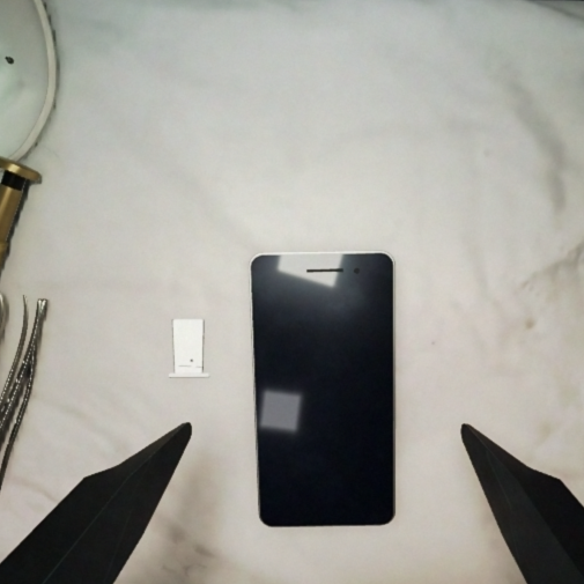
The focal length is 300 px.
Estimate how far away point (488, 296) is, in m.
0.168
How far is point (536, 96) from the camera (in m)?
0.159
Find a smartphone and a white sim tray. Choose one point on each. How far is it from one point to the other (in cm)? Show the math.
Smartphone: pixel (305, 401), depth: about 16.4 cm
White sim tray: pixel (187, 352), depth: about 16.9 cm
Difference in the image plane: about 7.1 cm
Depth difference = 16.9 - 16.4 = 0.5 cm
Total distance = sqrt(difference in the image plane^2 + depth difference^2) = sqrt(7.1^2 + 0.5^2) = 7.1 cm
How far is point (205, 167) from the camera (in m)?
0.162
